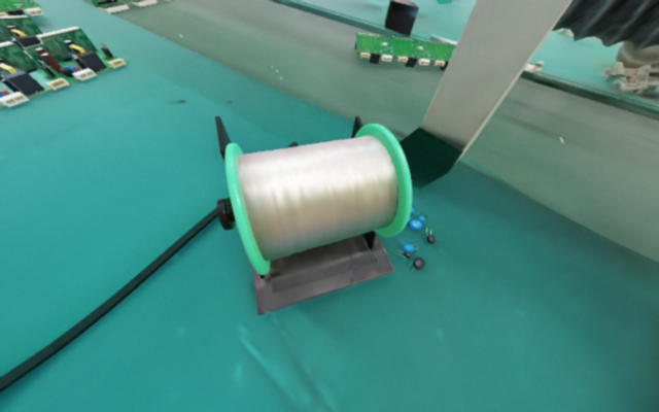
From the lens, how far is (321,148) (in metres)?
0.082

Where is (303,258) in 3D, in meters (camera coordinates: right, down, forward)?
(-0.019, 0.037, 0.138)

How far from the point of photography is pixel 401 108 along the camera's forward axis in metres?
0.291

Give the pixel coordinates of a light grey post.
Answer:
(481, 45)

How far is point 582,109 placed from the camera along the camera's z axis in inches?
13.20

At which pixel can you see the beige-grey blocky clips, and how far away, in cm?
(632,78), 35.7 cm

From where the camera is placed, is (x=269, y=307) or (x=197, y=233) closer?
(x=269, y=307)

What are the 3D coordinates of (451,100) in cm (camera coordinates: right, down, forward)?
(7.6, -6.6, 12.1)

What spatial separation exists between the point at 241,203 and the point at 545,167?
34.9 centimetres

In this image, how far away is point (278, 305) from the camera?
0.118 m

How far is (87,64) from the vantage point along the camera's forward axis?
24.7 centimetres

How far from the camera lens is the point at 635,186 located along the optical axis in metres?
0.234

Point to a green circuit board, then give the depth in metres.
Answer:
(89,60), 0.246 metres

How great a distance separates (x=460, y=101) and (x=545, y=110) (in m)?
0.359

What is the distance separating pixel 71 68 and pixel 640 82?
88.1 cm

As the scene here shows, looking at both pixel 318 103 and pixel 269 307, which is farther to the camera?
pixel 318 103

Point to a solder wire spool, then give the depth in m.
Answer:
[266,208], 0.069 m

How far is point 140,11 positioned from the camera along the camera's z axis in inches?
17.03

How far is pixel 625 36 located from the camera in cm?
12.8

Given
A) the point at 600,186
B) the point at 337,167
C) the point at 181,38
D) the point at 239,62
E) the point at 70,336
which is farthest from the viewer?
the point at 181,38

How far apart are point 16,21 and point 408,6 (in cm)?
64.1
